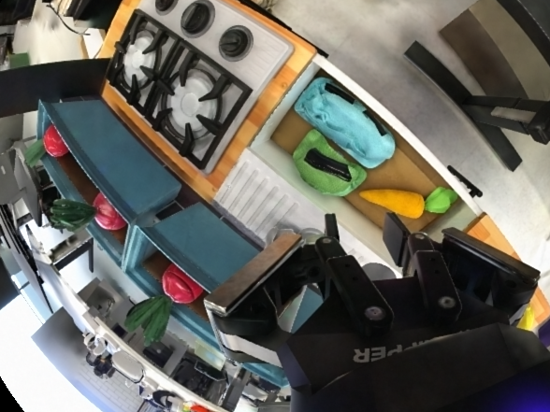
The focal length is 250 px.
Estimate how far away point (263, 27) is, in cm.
26.4
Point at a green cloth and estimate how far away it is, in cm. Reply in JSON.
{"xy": [318, 171], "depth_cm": 36.5}
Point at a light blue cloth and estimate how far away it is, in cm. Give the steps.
Position in the image: (331, 111)
Edge pixels: (306, 89), (390, 157)
Apparent span = √((390 − 306)² + (157 − 89)²) = 108 px
True span ≈ 16.6 cm
Depth = focal length × true span ÷ apparent span = 250 × 16.6 ÷ 108 = 38.4 cm
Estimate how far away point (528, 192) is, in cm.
78.4
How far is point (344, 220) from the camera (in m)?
0.381
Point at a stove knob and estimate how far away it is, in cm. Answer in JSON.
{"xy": [194, 13], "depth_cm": 24.8}
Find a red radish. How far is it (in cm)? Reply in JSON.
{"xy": [155, 317], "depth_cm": 21.0}
